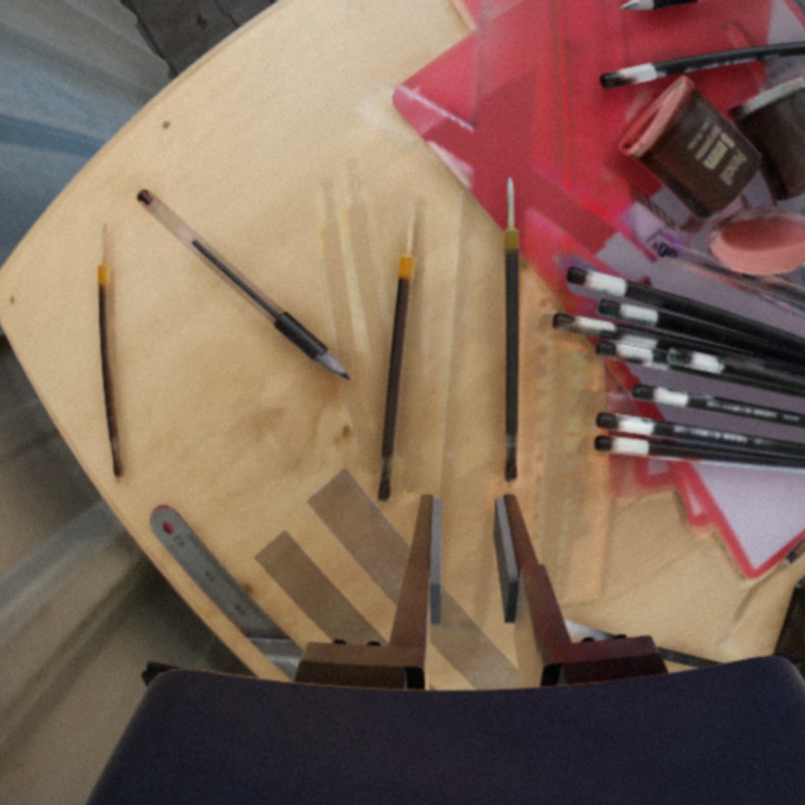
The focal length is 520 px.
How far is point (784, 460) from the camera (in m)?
0.213
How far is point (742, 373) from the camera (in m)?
0.196
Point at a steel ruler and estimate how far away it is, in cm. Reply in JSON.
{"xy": [234, 596], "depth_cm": 24.8}
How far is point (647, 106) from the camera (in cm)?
18.2
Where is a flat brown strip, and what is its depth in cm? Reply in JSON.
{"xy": [352, 622], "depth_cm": 25.1}
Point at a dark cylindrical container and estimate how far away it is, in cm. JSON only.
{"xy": [670, 148], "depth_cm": 15.9}
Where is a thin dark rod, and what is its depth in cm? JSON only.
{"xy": [405, 262], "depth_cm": 20.1}
